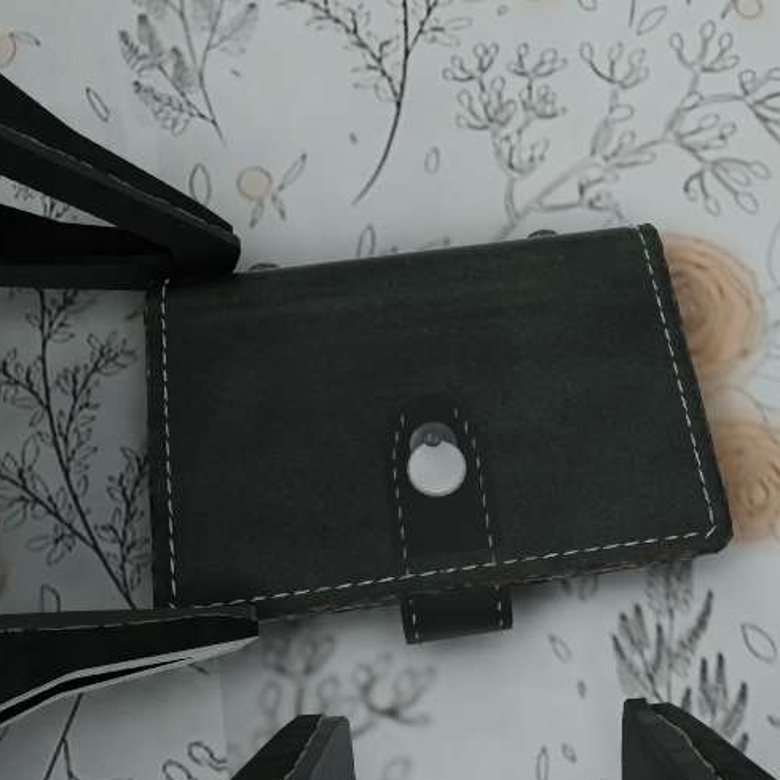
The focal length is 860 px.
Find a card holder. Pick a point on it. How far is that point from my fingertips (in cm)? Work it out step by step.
Where the fingertips would meet: pixel (487, 744), depth ~ 9.7 cm
Card holder: pixel (468, 375), depth ~ 16.7 cm
Forward = object depth - fingertip depth = 16.7 - 9.7 = 7.0 cm
Right of the fingertips ~ -0.4 cm
Down from the fingertips ~ -4.9 cm
Total distance = sqrt(forward**2 + right**2 + down**2) = sqrt(7.0**2 + (-0.4)**2 + (-4.9)**2) = 8.6 cm
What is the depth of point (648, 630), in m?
0.175
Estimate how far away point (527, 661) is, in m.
0.172
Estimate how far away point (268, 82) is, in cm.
20.9
